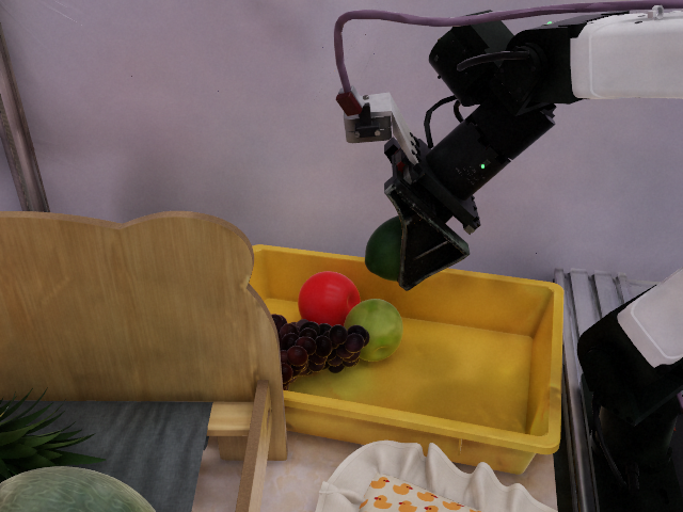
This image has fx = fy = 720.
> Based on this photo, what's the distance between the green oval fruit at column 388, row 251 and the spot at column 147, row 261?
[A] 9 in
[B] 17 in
[A] 9 in
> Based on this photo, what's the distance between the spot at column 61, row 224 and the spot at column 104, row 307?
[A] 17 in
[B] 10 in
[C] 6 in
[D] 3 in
[D] 3 in
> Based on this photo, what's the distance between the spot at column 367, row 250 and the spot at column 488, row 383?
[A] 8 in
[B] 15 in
[A] 8 in
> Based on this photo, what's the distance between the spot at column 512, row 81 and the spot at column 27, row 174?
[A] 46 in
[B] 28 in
[B] 28 in
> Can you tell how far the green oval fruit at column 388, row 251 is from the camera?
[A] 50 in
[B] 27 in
[B] 27 in
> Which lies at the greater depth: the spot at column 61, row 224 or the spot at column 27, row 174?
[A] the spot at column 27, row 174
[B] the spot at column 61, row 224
[A] the spot at column 27, row 174
